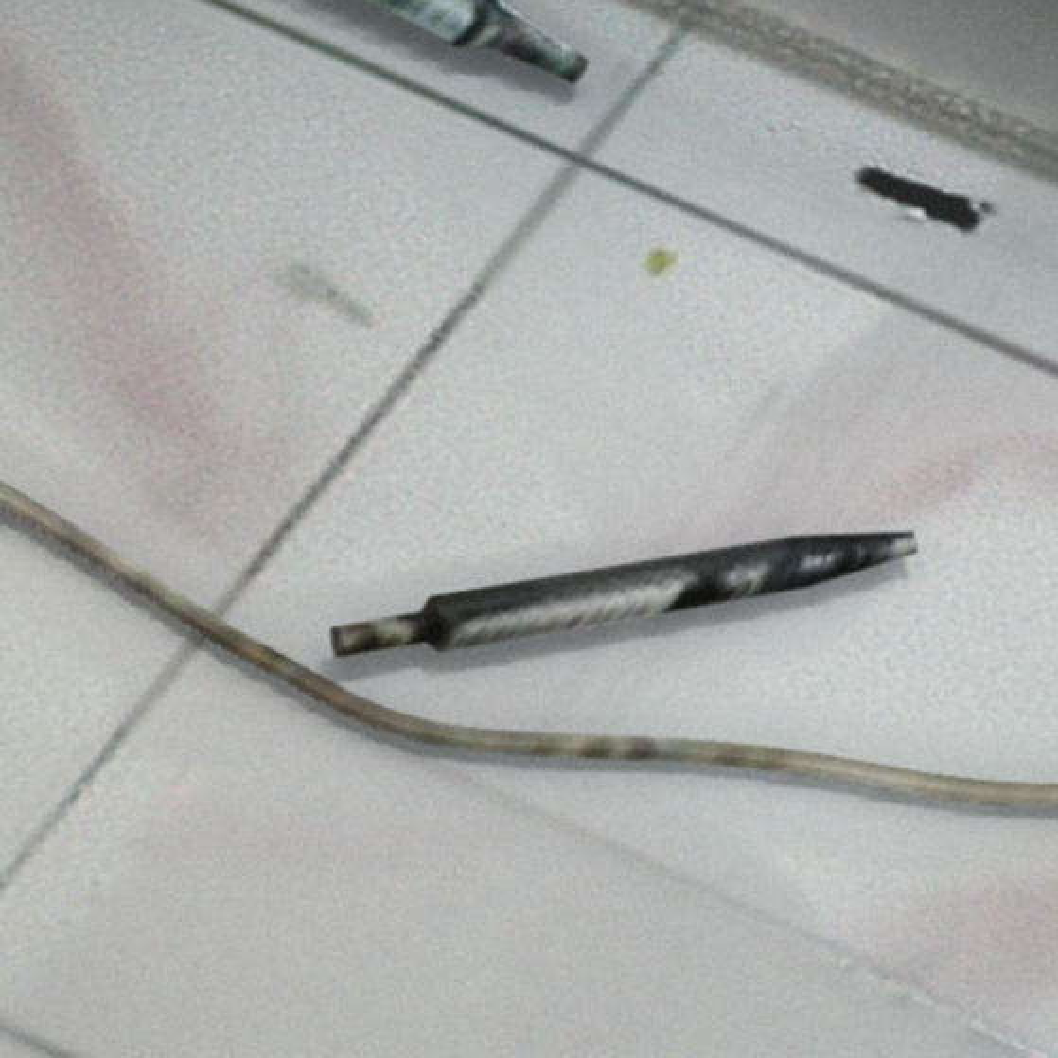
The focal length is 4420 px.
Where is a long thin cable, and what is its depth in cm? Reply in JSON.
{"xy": [106, 555], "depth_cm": 112.1}
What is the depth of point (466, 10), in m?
1.239
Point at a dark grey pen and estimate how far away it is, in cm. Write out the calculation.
Position in the image: (457, 627)
Edge pixels: (331, 643), (915, 538)
Span in pixels = sqrt((915 - 331)^2 + (643 - 538)^2) = 593 px
True span: about 15.5 cm
Depth = focal length * true span / span in pixels = 4420 * 15.5 / 593 = 115.5 cm
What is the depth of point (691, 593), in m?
1.122
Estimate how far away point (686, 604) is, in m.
1.123
